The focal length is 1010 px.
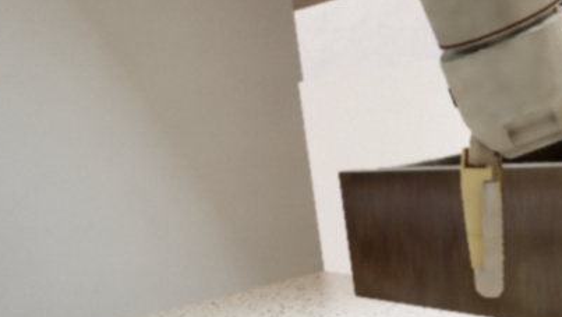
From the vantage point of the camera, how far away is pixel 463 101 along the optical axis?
1.976 feet

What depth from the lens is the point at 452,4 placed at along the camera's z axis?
0.582 meters

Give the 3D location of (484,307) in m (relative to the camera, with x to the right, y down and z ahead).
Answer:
(0.168, 0.123, 0.819)

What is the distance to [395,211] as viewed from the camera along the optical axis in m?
0.906

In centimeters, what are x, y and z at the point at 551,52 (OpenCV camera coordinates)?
(15.5, -6.1, 57.7)

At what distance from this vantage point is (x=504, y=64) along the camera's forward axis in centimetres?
58.2

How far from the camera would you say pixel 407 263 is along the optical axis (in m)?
0.901

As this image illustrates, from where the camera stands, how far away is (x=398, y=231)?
2.974ft

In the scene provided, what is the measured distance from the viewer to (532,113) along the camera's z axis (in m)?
0.586

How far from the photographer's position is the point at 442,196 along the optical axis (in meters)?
0.845

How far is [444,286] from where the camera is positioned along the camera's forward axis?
861mm
